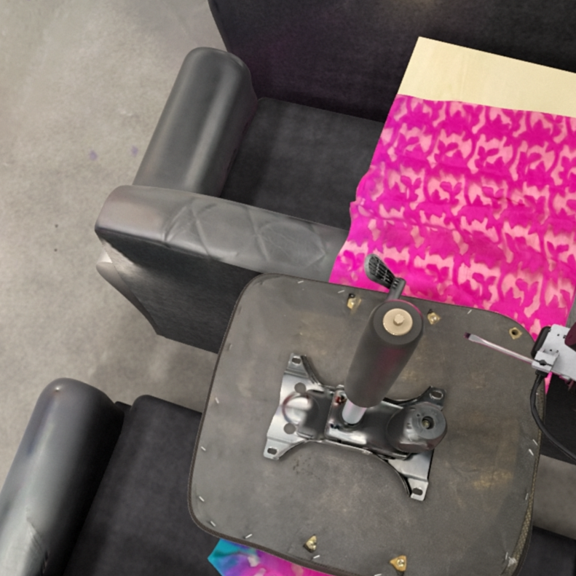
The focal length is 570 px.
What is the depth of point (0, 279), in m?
1.848
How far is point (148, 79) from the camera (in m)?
2.029
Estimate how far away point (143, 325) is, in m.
1.754
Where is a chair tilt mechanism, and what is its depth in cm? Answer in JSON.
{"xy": [355, 413], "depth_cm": 74.9}
